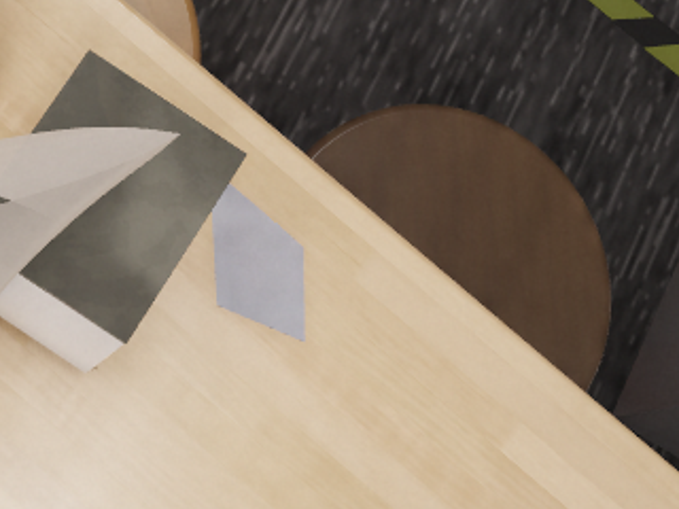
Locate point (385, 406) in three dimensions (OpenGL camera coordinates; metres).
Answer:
(0.030, -0.103, -1.115)

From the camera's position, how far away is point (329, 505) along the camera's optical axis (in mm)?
1091

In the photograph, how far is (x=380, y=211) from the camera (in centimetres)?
149.1

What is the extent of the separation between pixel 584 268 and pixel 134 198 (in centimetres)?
70.4

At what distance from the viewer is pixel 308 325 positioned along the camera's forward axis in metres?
1.110

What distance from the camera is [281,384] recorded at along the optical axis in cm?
109.7

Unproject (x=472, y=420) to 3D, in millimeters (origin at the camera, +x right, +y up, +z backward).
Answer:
(90, -114, -1131)

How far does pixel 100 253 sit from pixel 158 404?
18.3 centimetres

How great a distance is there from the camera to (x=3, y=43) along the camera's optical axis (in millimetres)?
1085

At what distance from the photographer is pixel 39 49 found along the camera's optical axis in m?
1.091

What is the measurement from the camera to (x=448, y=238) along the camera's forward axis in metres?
1.506

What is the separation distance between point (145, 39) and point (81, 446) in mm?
287

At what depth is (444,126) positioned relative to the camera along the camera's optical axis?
60.09 inches

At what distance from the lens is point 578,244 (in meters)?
1.542

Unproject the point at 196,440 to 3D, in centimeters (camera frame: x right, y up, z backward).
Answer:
(-9.5, -12.3, -107.3)
